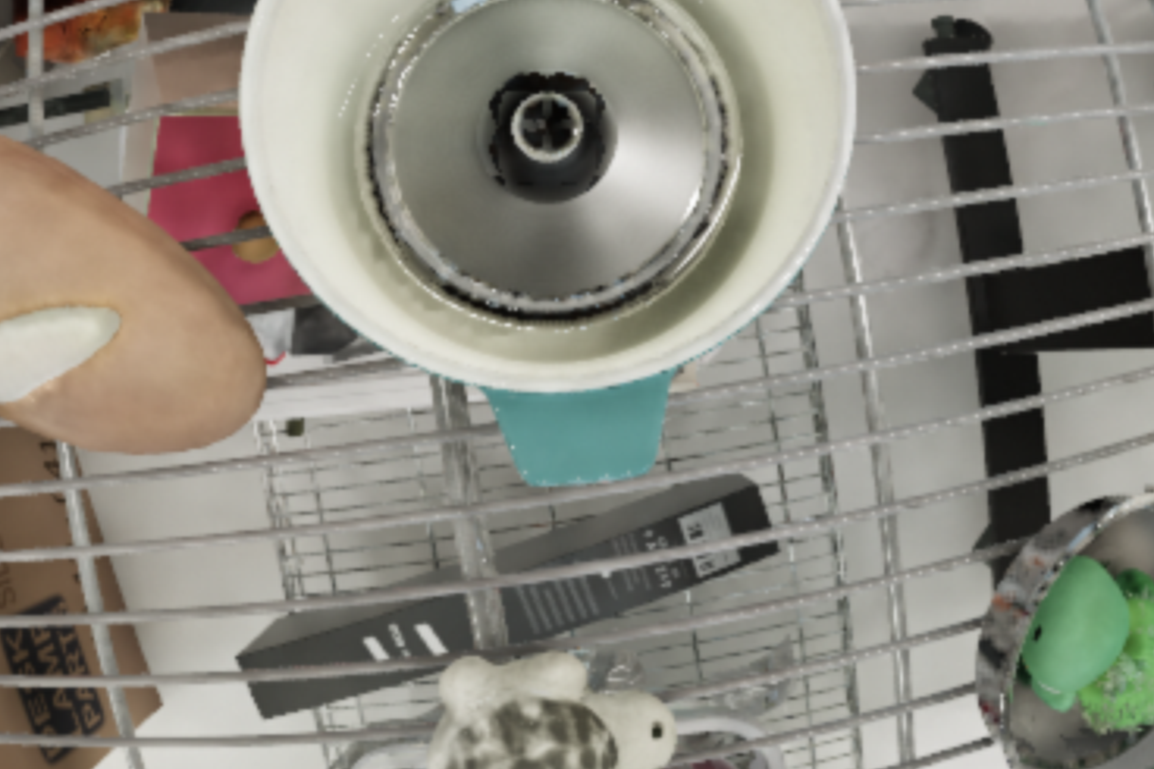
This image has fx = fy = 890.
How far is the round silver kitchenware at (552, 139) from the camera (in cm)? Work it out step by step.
Real size ~ 9.9 cm
Opposite edges: (413, 279), (683, 9)
Size in pixels = sqrt((683 - 413)**2 + (279 - 9)**2) = 382 px
Distance from the camera = focal length * real size / size in pixels = 890 * 9.9 / 382 = 23.1 cm
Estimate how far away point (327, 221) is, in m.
0.21
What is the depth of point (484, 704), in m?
0.20
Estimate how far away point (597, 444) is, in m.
0.17
